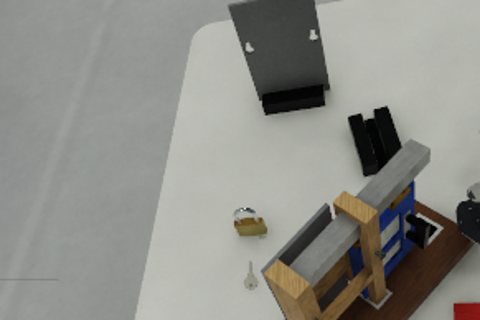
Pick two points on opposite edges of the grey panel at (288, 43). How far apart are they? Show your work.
Real span ≈ 11.8 cm
Opposite edges: (244, 53), (321, 37)
Apparent span = √((321 − 244)² + (53 − 37)²) = 79 px
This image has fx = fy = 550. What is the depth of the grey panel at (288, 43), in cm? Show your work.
Distance = focal length × real span / apparent span = 550 × 11.8 / 79 = 82.2 cm
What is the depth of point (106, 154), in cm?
187.3
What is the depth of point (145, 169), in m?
1.785
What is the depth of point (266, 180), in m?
0.854
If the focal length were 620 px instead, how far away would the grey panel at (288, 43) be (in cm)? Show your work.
Distance = focal length × real span / apparent span = 620 × 11.8 / 79 = 92.6 cm
